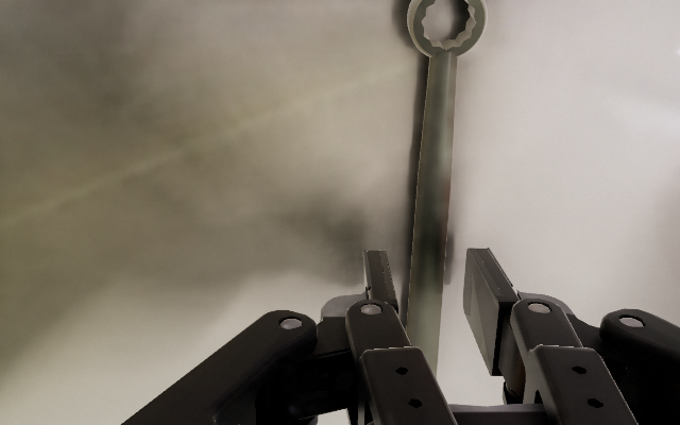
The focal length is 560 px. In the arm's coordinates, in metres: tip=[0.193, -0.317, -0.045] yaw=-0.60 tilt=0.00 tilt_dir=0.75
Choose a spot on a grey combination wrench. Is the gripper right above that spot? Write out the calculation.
Grey combination wrench: at (427, 318)
Spot straight below the gripper: (421, 270)
Error right in the image ≈ 0.002 m
Error up in the image ≈ -0.018 m
Image right, in the arm's axes = (cos(yaw), sin(yaw)) = (cos(-0.60), sin(-0.60)) = (0.825, -0.565)
Image up, in the arm's axes = (-sin(yaw), cos(yaw)) = (0.565, 0.825)
Move = error right * image right + error up * image up = 0.002 * (0.825, -0.565) + (-0.018) * (0.565, 0.825) = (-0.009, -0.016) m
New position = tip + move = (0.193, -0.317) + (-0.009, -0.016) = (0.184, -0.333) m
Length of the move = sqrt((-0.009)^2 + (-0.016)^2) = 0.018 m
Lined up (within 0.02 m)? 0.018 < 0.02, so yes
